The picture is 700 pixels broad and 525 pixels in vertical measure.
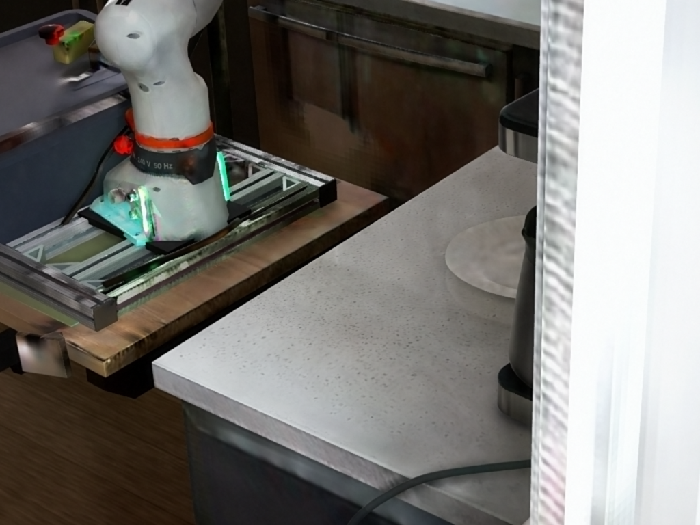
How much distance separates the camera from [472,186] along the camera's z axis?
2101mm

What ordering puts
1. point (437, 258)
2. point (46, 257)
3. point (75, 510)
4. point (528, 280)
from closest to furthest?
1. point (528, 280)
2. point (437, 258)
3. point (46, 257)
4. point (75, 510)

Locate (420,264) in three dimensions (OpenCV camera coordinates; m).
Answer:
(0.088, 0.002, 1.918)

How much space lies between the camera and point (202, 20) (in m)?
2.157

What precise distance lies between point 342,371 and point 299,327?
109 millimetres

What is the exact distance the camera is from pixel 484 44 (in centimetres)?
270.4

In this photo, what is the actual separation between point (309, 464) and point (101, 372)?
0.498m

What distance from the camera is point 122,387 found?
2.126 meters

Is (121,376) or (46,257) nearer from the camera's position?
(121,376)

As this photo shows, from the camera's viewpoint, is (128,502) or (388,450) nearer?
(388,450)

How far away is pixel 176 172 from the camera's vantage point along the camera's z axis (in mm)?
2206

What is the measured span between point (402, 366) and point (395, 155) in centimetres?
127.0

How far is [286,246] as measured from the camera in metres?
2.311

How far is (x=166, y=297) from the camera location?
219.2cm

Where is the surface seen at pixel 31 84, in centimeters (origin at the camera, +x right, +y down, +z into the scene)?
(-49.4, -27.7, 239.6)

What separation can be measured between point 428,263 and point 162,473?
132.1 cm

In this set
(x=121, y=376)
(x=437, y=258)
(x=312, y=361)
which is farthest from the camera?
(x=121, y=376)

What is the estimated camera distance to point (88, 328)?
6.979ft

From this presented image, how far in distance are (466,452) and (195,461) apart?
0.386m

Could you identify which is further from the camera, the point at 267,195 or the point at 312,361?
the point at 267,195

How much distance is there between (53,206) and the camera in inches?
91.66

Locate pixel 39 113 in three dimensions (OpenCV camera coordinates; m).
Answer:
(-0.462, -0.222, 2.298)

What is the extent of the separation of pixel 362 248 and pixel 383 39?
964mm
